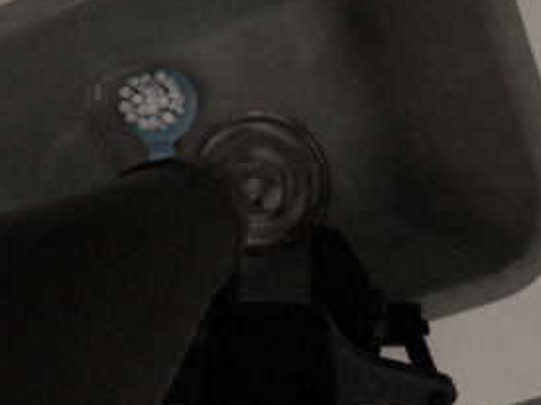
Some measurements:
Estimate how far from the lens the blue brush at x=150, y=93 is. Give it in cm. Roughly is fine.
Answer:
17 centimeters
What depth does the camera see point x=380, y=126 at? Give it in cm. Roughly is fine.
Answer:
19 centimeters
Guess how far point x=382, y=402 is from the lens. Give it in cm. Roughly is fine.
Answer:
10 centimeters
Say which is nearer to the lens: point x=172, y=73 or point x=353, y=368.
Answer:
point x=353, y=368
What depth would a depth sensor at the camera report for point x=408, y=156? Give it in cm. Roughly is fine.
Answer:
19 centimeters
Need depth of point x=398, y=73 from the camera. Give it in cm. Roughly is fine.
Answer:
18 centimeters
